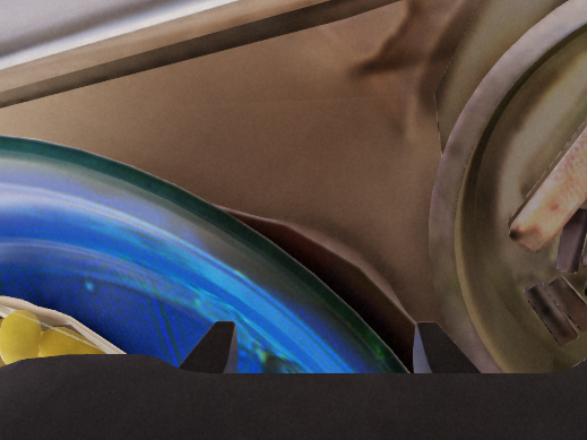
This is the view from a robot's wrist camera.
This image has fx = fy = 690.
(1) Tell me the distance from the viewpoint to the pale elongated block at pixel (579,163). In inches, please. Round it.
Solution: 10in
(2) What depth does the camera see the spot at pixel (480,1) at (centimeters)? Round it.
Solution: 27cm
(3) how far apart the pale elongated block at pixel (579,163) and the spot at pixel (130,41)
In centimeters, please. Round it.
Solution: 17cm
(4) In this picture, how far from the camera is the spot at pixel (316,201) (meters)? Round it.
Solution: 0.31m
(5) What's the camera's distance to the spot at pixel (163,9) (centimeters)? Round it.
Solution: 19cm
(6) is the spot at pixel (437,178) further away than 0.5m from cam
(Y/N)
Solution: N
